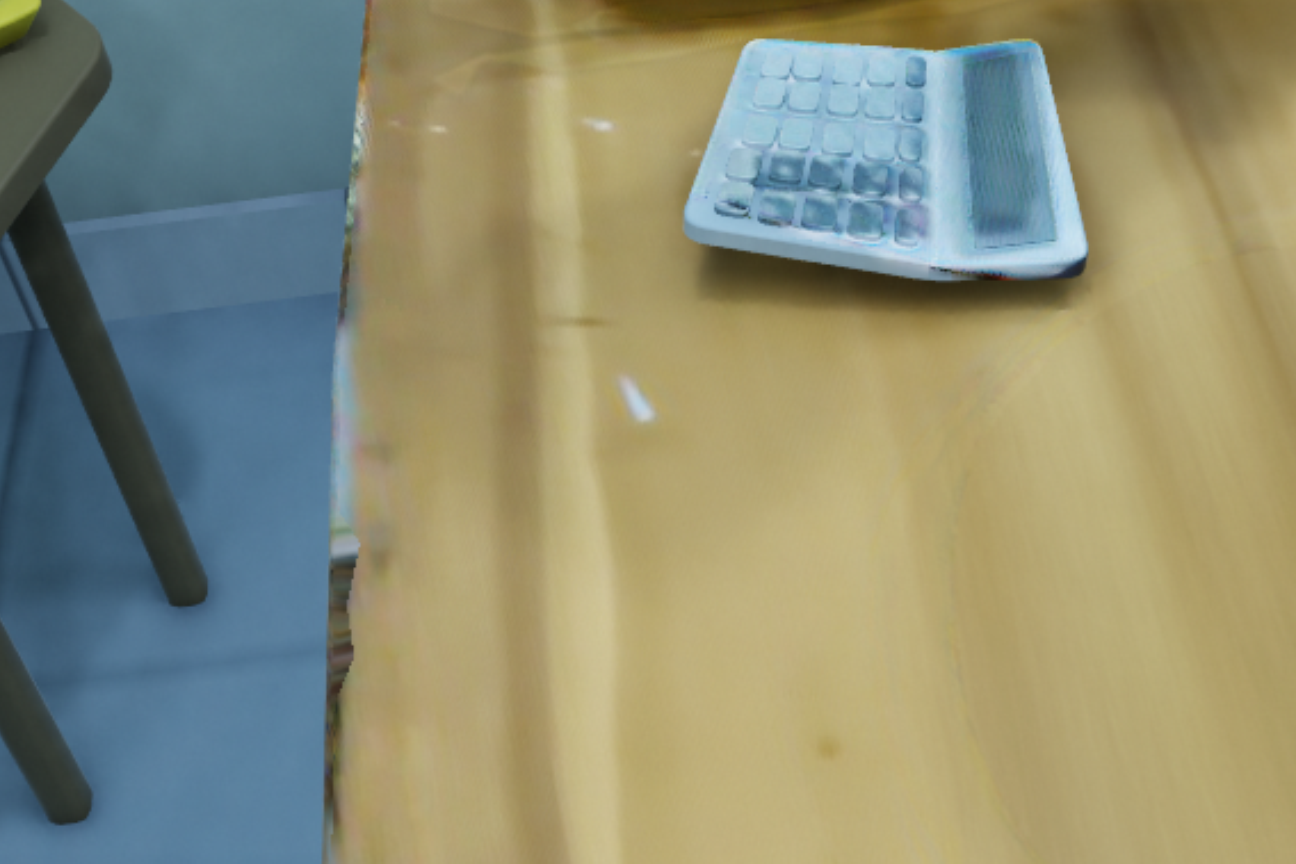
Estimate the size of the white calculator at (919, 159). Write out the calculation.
True span ~ 12.3 cm
Opposite edges: (702, 159), (1067, 159)
Span in the image = 1067 - 702 = 365 px
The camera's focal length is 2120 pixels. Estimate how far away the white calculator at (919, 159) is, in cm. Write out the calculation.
Depth = focal length * true span / span in the image = 2120 * 12.3 / 365 = 71.4 cm
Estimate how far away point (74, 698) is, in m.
1.537
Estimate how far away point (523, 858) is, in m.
0.569
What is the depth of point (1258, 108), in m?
0.755
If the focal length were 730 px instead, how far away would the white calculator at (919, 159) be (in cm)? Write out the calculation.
Depth = focal length * true span / span in the image = 730 * 12.3 / 365 = 24.6 cm
